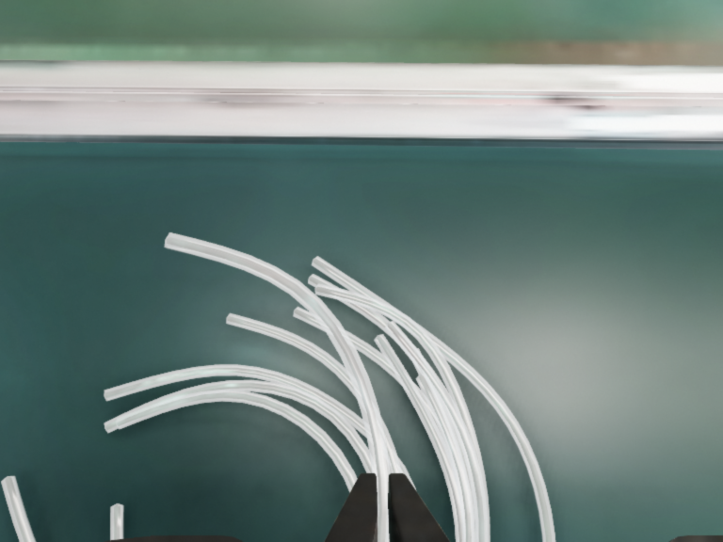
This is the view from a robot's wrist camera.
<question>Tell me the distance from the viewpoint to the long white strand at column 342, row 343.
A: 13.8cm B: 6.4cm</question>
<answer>A</answer>
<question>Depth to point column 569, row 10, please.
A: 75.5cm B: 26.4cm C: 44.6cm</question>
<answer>B</answer>
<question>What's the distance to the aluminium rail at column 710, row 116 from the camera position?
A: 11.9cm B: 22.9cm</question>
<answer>B</answer>
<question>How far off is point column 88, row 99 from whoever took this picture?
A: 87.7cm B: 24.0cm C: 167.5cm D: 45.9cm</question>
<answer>B</answer>
